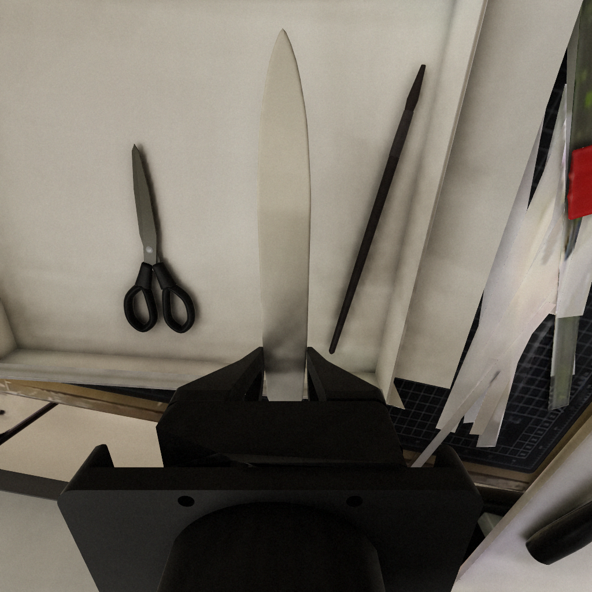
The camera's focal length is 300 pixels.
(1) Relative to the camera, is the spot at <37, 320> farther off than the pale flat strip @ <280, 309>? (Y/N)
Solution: Y
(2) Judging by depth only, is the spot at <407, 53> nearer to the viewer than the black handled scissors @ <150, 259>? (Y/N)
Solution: Y
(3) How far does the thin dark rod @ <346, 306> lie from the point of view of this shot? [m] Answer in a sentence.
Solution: Seen from the camera, the thin dark rod @ <346, 306> lies at a depth of 0.22 m.
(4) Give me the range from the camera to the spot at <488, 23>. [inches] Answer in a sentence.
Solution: From the viewpoint of this photo, the spot at <488, 23> is 6 in away.
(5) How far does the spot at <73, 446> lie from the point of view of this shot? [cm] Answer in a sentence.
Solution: The spot at <73, 446> is at a depth of 142 cm.
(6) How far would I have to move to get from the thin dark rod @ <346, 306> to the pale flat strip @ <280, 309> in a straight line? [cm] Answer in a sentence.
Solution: A straight line from the thin dark rod @ <346, 306> to the pale flat strip @ <280, 309> would be 8 cm long.
